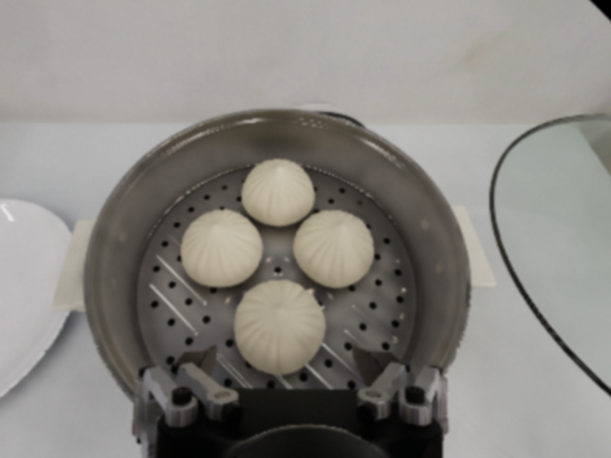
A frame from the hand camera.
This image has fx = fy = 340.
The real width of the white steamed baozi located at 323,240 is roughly 2.9in.
